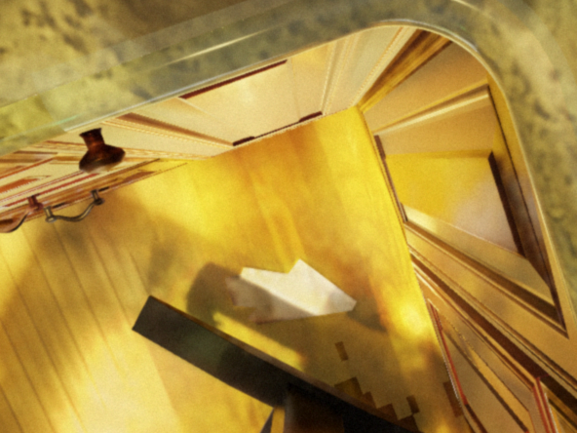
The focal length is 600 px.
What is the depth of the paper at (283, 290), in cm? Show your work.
Actual size: about 20.2 cm
Opposite edges: (231, 299), (332, 283)
Size in the image = sqrt((332 - 231)^2 + (299 - 283)^2) = 102 px
Distance = focal length * actual size / size in the image = 600 * 20.2 / 102 = 118.8 cm
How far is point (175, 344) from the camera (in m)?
1.075
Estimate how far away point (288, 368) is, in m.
1.091
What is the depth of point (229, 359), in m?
1.066
